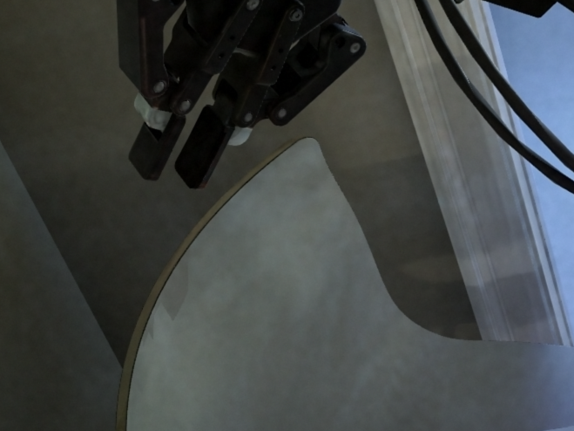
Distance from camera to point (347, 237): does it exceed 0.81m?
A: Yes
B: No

A

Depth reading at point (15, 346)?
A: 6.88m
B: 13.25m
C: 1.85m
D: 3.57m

C

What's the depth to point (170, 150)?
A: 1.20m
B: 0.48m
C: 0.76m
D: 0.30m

C

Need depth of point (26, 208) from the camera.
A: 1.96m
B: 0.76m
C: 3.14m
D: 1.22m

A

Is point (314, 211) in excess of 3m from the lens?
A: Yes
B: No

B

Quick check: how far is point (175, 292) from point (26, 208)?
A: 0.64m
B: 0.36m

B

